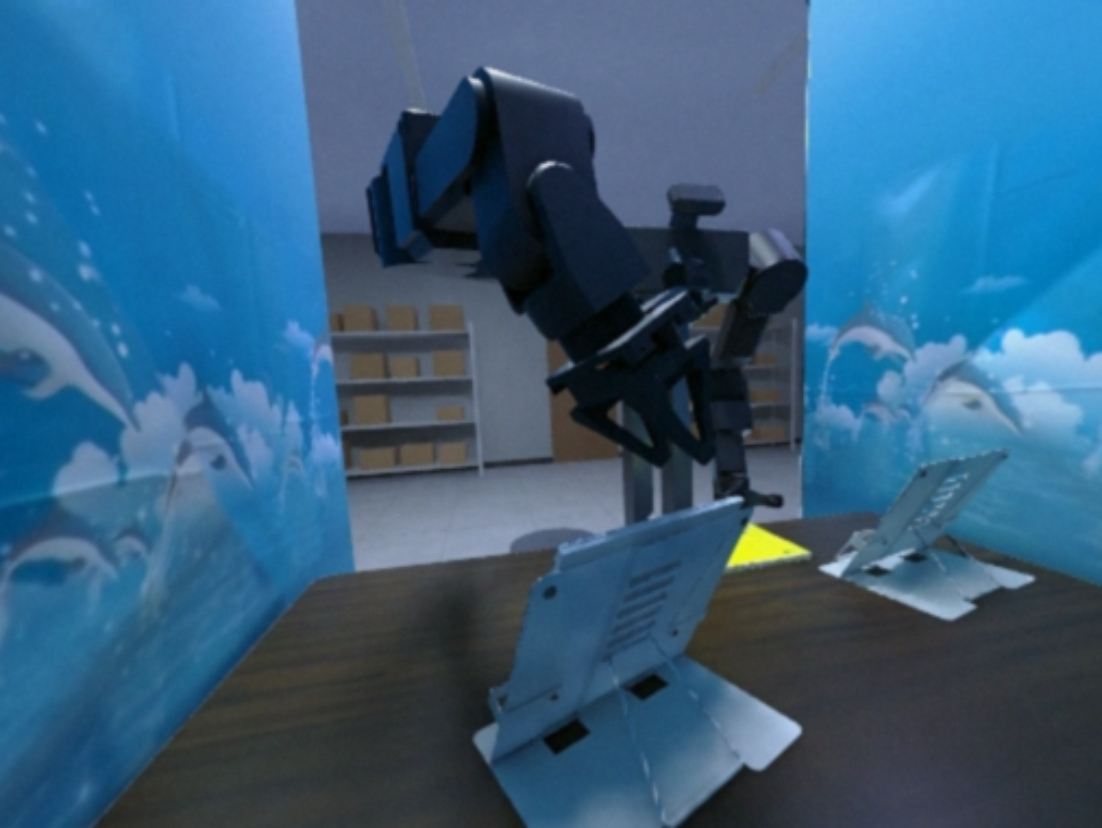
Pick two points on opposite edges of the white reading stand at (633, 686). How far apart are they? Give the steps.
Actual span ≈ 17.7 cm
Opposite edges: (591, 560), (679, 823)
Apparent span = √((679 - 591)² + (823 - 560)²) = 277 px
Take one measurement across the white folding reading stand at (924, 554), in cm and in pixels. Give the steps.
Actual span ≈ 15.5 cm
Opposite edges: (910, 481), (937, 616)
Apparent span = √((937 - 910)² + (616 - 481)²) = 138 px
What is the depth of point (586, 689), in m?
0.349
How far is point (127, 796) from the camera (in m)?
0.313
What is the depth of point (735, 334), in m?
0.986
